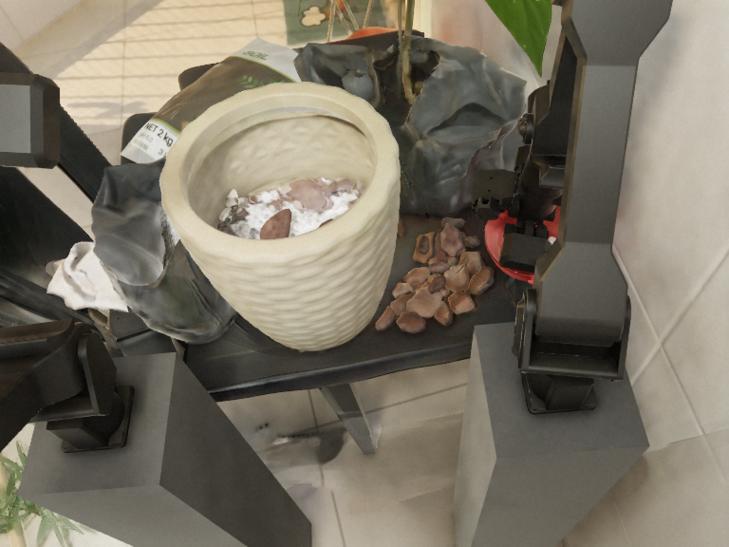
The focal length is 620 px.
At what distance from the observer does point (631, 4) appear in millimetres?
434

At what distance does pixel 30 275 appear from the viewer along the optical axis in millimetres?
927

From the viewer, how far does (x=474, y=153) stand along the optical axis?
2.706 ft

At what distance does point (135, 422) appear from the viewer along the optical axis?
0.63 m

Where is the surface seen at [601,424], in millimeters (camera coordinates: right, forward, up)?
(223, 583, -142)

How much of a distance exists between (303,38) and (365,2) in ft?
1.02

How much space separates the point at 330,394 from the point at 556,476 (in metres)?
0.59

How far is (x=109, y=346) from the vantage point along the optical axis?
0.98m

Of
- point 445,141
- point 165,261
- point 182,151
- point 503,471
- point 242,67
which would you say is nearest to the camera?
point 503,471

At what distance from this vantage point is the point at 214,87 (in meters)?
1.06

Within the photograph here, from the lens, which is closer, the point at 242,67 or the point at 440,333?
the point at 440,333

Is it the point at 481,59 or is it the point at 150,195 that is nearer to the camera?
the point at 481,59

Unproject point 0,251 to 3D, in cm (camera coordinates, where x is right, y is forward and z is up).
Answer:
(-52.2, 88.7, 3.2)

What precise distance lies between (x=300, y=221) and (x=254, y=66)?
1.314 feet

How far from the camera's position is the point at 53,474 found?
1.986 ft

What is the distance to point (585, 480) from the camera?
658mm

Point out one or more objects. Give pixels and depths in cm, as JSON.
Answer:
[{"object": "brown stone", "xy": [310, 193], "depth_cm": 83.4}, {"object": "beige planter", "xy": [255, 275], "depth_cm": 62.8}]

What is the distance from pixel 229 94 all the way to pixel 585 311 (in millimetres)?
749
